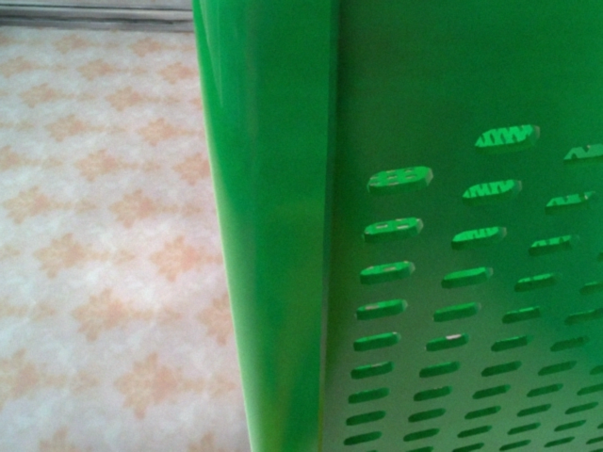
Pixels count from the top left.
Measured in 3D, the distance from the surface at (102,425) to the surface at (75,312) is 0.12 m.
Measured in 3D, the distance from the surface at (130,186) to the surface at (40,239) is 0.12 m.
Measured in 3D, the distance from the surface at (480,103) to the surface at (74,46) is 0.91 m.
